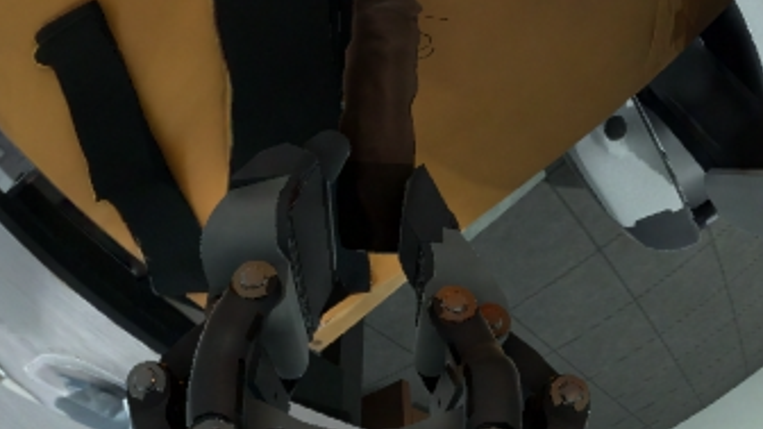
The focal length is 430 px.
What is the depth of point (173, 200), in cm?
28.6
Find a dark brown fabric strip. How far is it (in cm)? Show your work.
Pixel: (382, 171)
Edges: (340, 117), (412, 120)
Span in pixels = √((412 - 340)² + (120 - 117)²) = 72 px
Actual span ≈ 2.2 cm
Depth = focal length · actual span / span in pixels = 430 · 2.2 / 72 = 13.1 cm
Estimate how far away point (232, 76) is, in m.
0.242
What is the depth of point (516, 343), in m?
0.087
